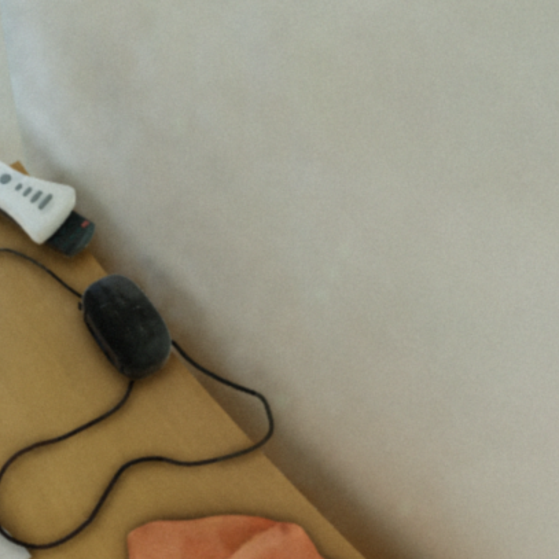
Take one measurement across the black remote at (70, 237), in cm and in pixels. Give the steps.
Actual span ≈ 4.8 cm
Edge pixels: (57, 252), (87, 219)
Span in the image = √((87 − 57)² + (252 − 219)²) = 45 px
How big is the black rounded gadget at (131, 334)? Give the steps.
Actual span ≈ 10.5 cm
Edge pixels: (96, 281), (156, 372)
Span in the image = √((156 − 96)² + (372 − 281)²) = 109 px
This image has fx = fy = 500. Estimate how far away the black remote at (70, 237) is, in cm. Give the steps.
Depth = focal length × actual span ÷ span in the image = 500 × 4.8 ÷ 45 = 53.3 cm
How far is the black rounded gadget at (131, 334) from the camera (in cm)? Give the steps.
Depth = focal length × actual span ÷ span in the image = 500 × 10.5 ÷ 109 = 48.2 cm
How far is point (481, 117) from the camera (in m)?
0.18
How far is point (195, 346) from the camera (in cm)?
55.4
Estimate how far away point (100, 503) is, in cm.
39.1
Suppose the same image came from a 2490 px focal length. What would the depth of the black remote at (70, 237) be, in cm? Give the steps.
Depth = focal length × actual span ÷ span in the image = 2490 × 4.8 ÷ 45 = 265.6 cm
